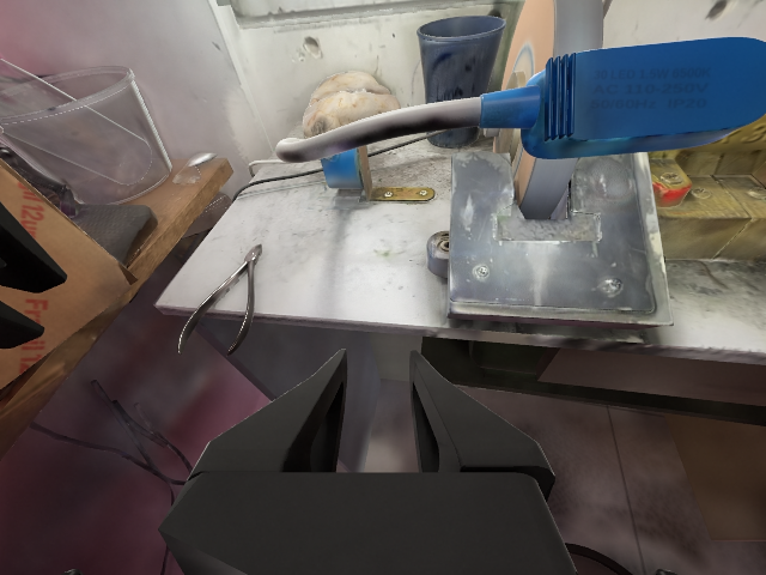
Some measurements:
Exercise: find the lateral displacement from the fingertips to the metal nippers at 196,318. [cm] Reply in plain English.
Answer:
The horizontal offset in the image from the tool tip to the metal nippers at 196,318 is 13.0 cm to the left.
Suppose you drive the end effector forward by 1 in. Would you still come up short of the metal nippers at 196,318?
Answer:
Yes.
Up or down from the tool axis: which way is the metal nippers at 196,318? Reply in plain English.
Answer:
In the gripper's own frame, pointing straight at the metal nippers at 196,318 requires the gripper to move down.
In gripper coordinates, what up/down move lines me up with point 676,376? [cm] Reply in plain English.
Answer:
The up/down move of the end effector in its own frame that lines it up with point 676,376 is 8.2 cm down.
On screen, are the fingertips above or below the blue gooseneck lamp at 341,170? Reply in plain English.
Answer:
The fingertips appear below the blue gooseneck lamp at 341,170 in the photo.
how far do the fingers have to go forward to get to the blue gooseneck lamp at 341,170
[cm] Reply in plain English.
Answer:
Looking down the gripper's axis, the fingertips are behind the blue gooseneck lamp at 341,170 by 17.5 cm.
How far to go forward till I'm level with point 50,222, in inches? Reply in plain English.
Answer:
In the gripper's forward direction, the gap from the tips to point 50,222 measures 3.4 in.
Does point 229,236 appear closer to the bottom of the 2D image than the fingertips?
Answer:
No.
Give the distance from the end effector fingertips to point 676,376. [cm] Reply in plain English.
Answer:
The straight-line distance between the gripper tips and point 676,376 is 26.7 cm.
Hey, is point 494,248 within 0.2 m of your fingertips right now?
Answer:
Yes.
